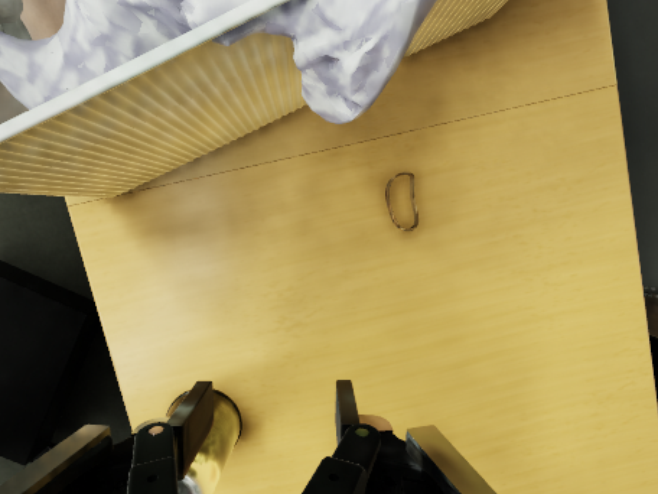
i need the depth for the spot at (575,78)
[a] 55.9 cm [b] 9.6 cm [c] 31.1 cm [d] 17.3 cm
c
How far is the spot at (474,447) from me, looking through this camera?
[a] 10.3 cm [b] 32.0 cm [c] 15.0 cm [d] 21.9 cm
b
Estimate the camera's range to the spot at (560,32).
[a] 30.8 cm [b] 53.1 cm
a
